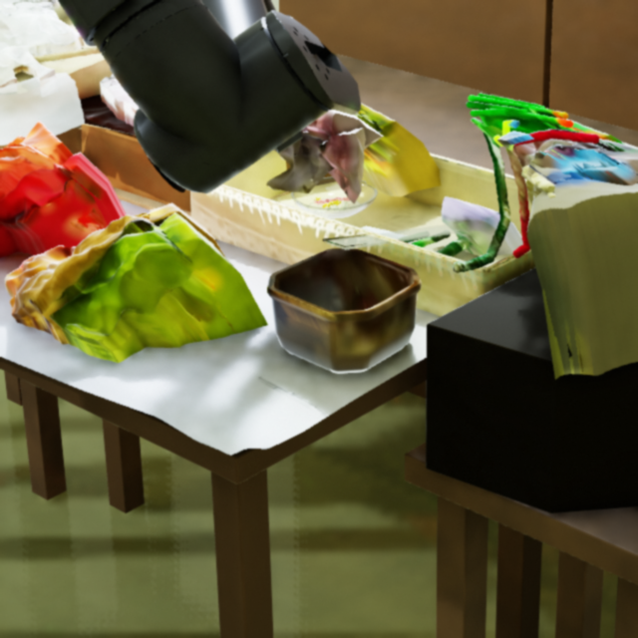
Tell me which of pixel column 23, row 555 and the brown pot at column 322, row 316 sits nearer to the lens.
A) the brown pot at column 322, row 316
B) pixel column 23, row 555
A)

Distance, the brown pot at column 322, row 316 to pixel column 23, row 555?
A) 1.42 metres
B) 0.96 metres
B)

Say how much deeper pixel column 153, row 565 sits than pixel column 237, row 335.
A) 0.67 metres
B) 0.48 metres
A)

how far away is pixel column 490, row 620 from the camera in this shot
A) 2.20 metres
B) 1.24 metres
A)

